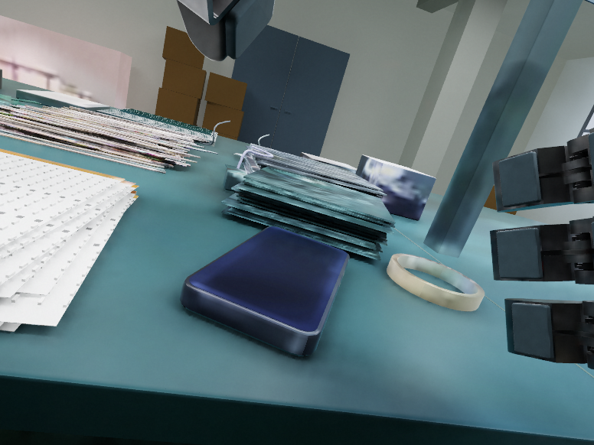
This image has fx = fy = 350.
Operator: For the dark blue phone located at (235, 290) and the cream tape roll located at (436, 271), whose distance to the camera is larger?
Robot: The cream tape roll
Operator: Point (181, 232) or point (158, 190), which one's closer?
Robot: Point (181, 232)
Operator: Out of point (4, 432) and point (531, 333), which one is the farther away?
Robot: Point (4, 432)
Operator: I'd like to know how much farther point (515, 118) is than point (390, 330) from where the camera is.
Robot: 20.5 cm
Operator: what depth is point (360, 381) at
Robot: 17.6 cm
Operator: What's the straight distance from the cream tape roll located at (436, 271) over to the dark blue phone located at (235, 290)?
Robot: 25.8 cm
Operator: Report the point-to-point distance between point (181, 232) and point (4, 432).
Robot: 91.3 cm
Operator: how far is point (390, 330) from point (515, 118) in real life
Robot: 34.8 cm
